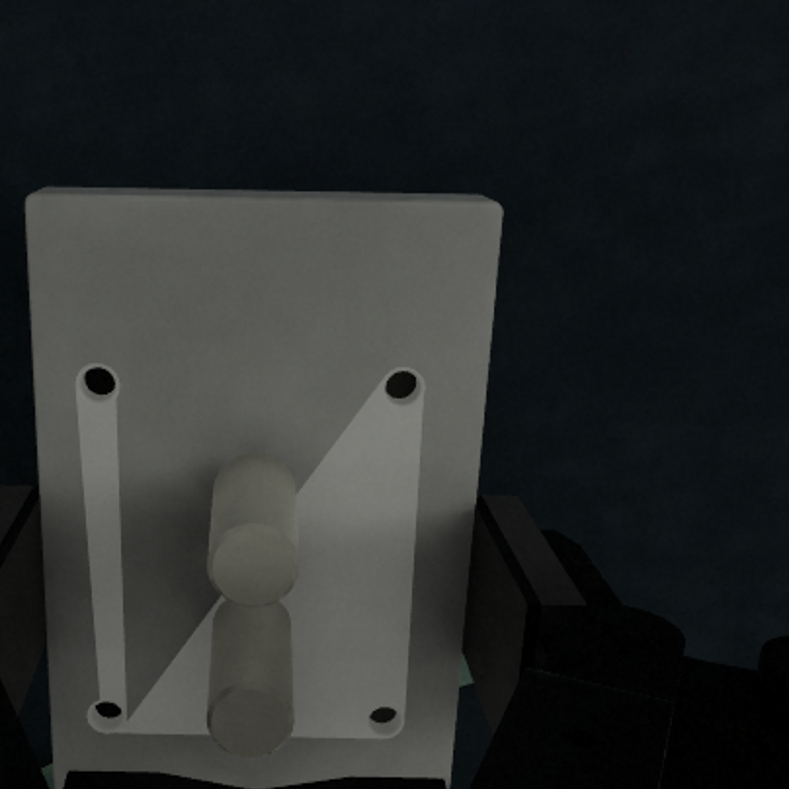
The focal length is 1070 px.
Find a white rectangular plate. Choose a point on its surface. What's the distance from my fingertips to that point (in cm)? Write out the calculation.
Where the fingertips would meet: at (256, 559), depth ≈ 15.3 cm
White rectangular plate: at (332, 502), depth ≈ 14.5 cm
Forward = object depth - fingertip depth = 14.5 - 15.3 = -0.8 cm
Right of the fingertips ≈ 1.0 cm
Down from the fingertips ≈ -0.8 cm
Distance = sqrt(forward^2 + right^2 + down^2) = sqrt((-0.8)^2 + 1.0^2 + (-0.8)^2) = 1.5 cm
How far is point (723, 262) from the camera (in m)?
0.216
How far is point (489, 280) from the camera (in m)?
0.135
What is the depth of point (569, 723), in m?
0.084
